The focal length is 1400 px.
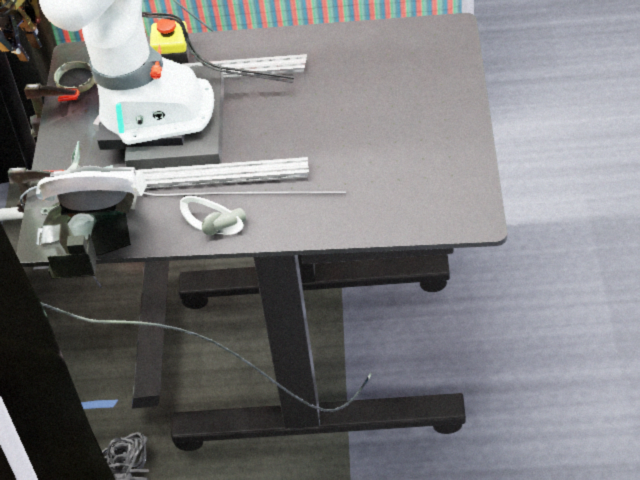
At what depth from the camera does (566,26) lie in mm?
4124

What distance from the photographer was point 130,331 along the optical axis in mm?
3513

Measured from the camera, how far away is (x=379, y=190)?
2.61m

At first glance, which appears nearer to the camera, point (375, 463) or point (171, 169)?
point (171, 169)

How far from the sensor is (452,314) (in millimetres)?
3466

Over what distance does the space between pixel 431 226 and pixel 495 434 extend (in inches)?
33.76

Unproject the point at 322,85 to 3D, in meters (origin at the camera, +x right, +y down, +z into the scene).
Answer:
(0.005, -0.310, 2.811)

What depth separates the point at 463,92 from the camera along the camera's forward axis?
108.85 inches

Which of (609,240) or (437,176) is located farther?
(609,240)

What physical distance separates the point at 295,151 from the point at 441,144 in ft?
0.92

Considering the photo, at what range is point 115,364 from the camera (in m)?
3.45

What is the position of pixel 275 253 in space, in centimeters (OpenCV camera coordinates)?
(-8.1, 2.5, 254.2)

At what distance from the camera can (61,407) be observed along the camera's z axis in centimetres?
231.8

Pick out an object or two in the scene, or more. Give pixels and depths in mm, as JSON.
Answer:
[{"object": "headset", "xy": [89, 179], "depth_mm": 2415}, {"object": "tape roll", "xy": [91, 79], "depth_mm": 2850}]

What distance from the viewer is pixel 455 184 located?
2.61 metres

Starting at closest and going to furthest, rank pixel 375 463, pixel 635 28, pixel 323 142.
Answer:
pixel 323 142 → pixel 375 463 → pixel 635 28

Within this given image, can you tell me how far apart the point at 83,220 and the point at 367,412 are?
891 millimetres

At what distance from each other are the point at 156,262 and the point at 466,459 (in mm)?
929
